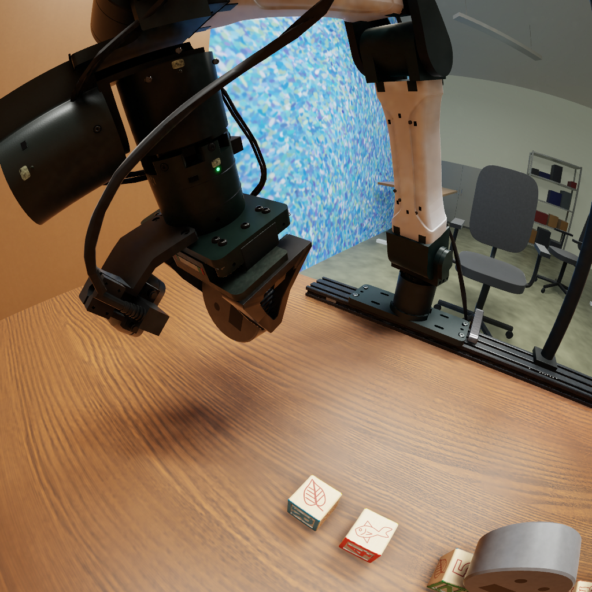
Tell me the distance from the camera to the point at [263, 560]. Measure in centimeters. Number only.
15.5

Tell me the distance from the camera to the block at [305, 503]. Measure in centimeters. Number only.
17.8

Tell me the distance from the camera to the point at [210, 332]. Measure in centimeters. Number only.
41.7

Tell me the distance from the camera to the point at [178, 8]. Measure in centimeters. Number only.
7.9

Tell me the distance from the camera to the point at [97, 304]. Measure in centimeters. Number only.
12.3

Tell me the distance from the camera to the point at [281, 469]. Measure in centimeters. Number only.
23.3

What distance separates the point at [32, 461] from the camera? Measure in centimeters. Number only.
18.0

